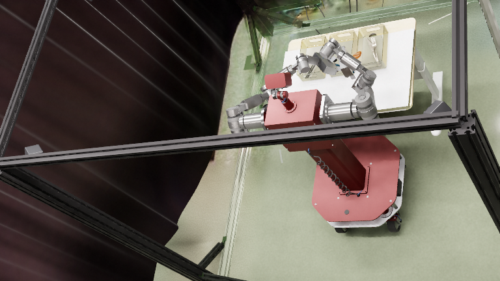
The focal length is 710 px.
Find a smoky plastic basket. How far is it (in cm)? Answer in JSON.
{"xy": [379, 34], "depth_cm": 409.8}
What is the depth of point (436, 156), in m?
4.269
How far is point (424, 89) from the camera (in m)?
4.530
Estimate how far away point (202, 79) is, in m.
5.103
